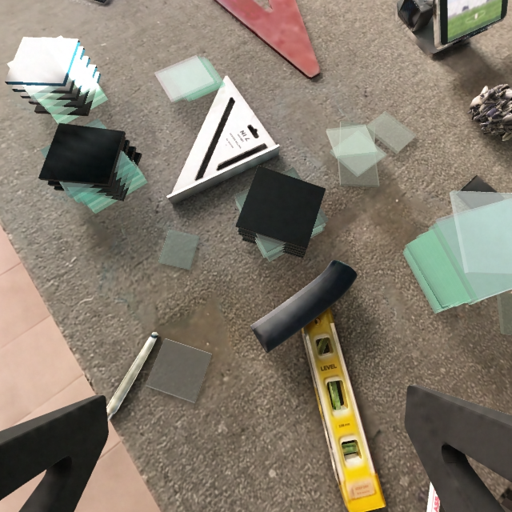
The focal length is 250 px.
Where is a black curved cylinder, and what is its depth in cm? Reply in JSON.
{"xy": [311, 299], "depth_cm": 30.3}
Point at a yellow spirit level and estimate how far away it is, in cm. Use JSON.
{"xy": [364, 492], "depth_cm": 28.1}
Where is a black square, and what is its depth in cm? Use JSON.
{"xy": [77, 144], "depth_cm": 35.5}
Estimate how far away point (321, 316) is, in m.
0.333
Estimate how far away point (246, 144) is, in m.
0.413
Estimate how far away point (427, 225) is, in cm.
38.4
